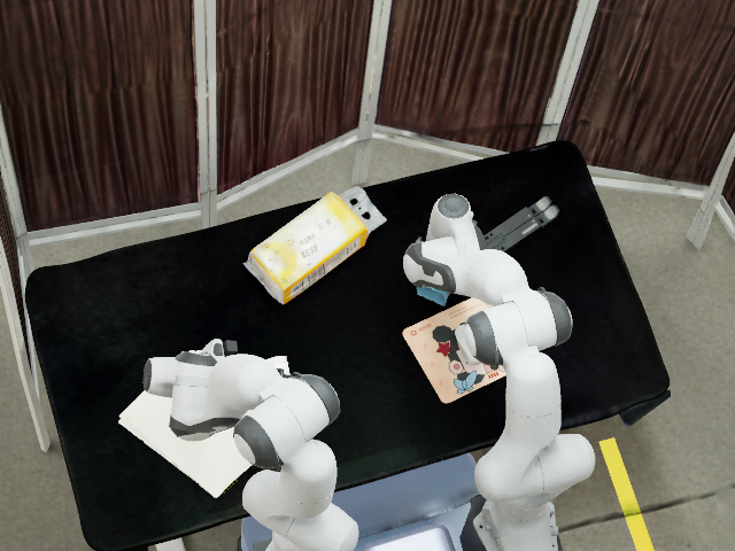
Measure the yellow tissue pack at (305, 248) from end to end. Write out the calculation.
Real span ≈ 33.7 cm
Edge pixels: (260, 283), (370, 200)
Span in the image = √((370 − 260)² + (283 − 200)²) = 138 px
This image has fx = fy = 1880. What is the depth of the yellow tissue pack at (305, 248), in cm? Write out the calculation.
Distance = focal length × real span ÷ span in the image = 1880 × 33.7 ÷ 138 = 459.1 cm
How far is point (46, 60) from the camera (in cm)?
422.5
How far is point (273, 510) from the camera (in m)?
3.754
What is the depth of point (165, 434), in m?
4.256
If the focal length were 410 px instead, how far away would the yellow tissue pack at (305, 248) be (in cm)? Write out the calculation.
Distance = focal length × real span ÷ span in the image = 410 × 33.7 ÷ 138 = 100.1 cm
